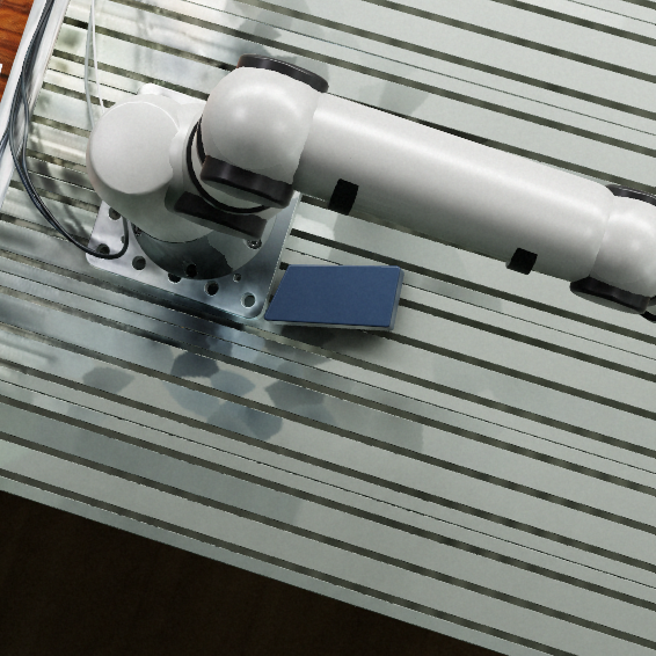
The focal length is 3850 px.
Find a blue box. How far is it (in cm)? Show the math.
Position in the image: (307, 301)
Endpoints: (276, 291), (399, 298)
Size in the image = sqrt((399 - 276)**2 + (298 - 291)**2) = 123 px
Physical size ~ 13.9 cm
Distance = focal length * physical size / size in the image = 3850 * 13.9 / 123 = 435.1 cm
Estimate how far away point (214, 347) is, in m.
4.364
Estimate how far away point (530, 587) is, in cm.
424.6
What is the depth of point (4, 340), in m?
4.421
